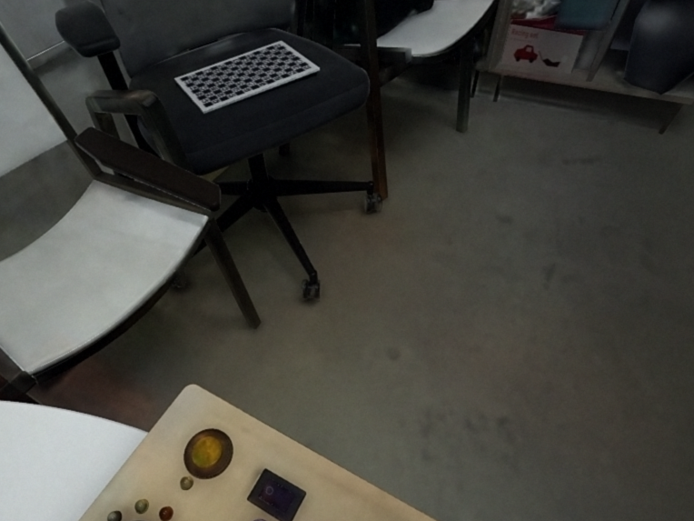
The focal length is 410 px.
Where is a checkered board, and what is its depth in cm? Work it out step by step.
Pixel: (225, 91)
Endpoints: (188, 96), (301, 55)
Size in pixels = √((301 − 188)² + (96 − 55)²) = 120 px
Real size ≈ 29.2 cm
Distance from the camera = focal length × real size / size in pixels = 410 × 29.2 / 120 = 99.8 cm
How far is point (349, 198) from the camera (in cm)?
146.0
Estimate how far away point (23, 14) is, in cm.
91.2
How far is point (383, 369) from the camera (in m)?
1.052
